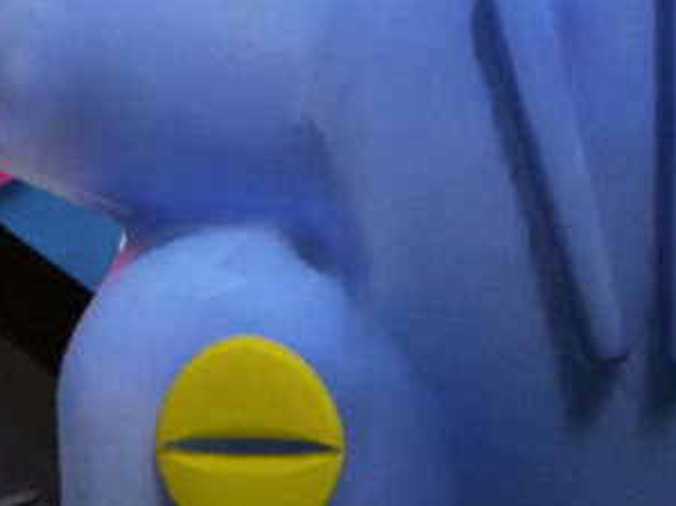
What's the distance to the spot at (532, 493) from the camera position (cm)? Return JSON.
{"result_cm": 9.7}
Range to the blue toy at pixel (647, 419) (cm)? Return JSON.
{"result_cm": 9.4}
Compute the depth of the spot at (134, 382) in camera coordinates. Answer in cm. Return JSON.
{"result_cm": 9.4}
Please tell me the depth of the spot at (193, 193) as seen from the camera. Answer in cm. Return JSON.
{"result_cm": 9.6}
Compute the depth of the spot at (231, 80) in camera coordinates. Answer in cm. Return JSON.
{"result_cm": 9.0}
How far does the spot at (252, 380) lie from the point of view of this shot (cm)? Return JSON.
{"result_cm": 9.2}
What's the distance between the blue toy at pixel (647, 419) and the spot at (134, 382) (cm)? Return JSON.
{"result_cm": 3.2}
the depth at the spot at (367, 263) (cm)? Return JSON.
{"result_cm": 9.1}
